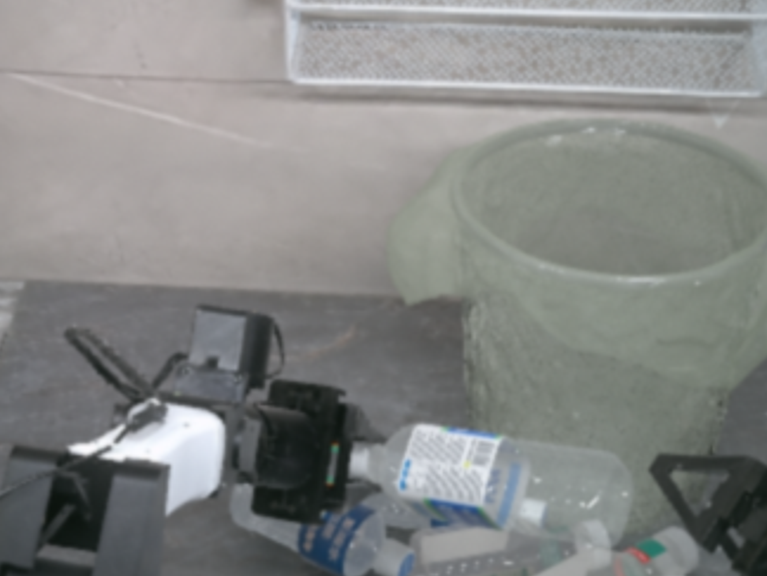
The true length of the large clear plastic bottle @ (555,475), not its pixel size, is 20 cm.
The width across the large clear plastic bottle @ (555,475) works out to 7 cm.
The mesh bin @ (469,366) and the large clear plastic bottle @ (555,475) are 30 cm apart.
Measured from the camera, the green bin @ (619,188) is 185 cm away.
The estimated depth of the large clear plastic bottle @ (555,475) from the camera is 149 cm.
